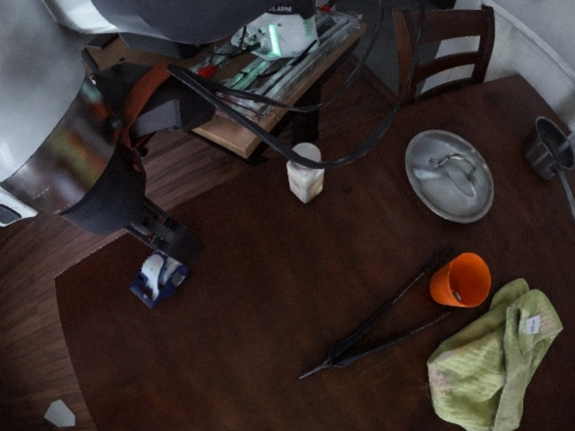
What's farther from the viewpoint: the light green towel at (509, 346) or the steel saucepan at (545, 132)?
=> The steel saucepan
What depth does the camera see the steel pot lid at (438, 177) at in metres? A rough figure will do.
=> 0.40 m
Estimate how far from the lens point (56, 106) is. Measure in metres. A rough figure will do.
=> 0.08 m
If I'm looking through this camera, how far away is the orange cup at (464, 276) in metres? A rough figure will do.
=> 0.35 m
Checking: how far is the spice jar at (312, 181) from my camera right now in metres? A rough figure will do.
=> 0.38 m
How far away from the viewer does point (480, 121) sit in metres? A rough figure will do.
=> 0.49 m
